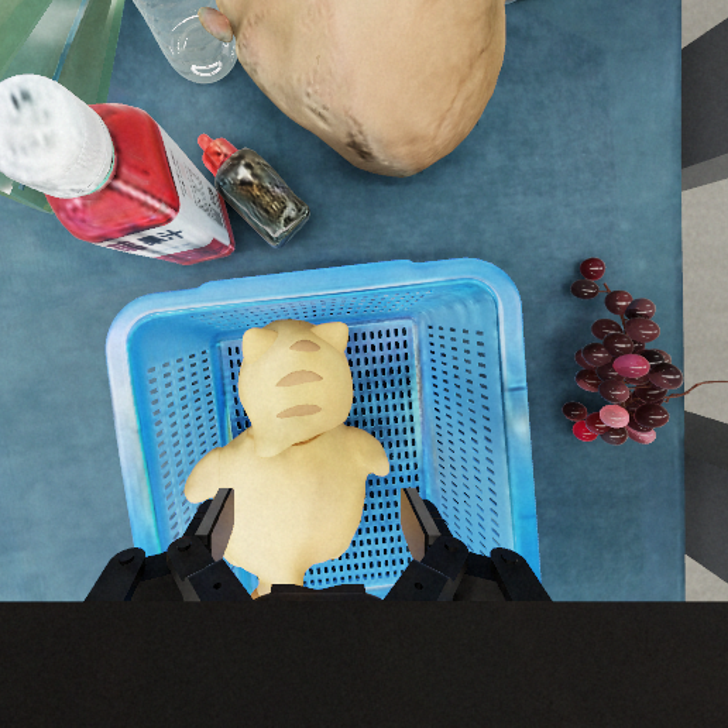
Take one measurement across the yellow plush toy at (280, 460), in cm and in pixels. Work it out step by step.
True size ~ 17.2 cm
Endpoints: (243, 335), (312, 564)
Size in the image = sqrt((312 - 243)**2 + (564 - 335)**2) = 239 px
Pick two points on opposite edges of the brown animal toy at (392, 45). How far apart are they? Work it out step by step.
True size ~ 18.1 cm
Endpoints: (217, 6), (500, 69)
Size in the image = sqrt((500 - 217)**2 + (69 - 6)**2) = 290 px
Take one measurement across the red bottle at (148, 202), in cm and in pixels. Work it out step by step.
True size ~ 6.8 cm
Endpoints: (125, 251), (177, 145)
Size in the image = sqrt((177 - 125)**2 + (251 - 145)**2) = 118 px
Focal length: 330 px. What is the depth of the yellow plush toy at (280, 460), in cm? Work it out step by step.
Depth = focal length * true size / size in the image = 330 * 17.2 / 239 = 23.7 cm
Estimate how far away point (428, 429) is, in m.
0.313
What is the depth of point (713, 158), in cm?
37.8
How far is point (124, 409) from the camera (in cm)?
21.1
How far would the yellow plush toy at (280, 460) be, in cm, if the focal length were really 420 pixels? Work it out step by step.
Depth = focal length * true size / size in the image = 420 * 17.2 / 239 = 30.2 cm
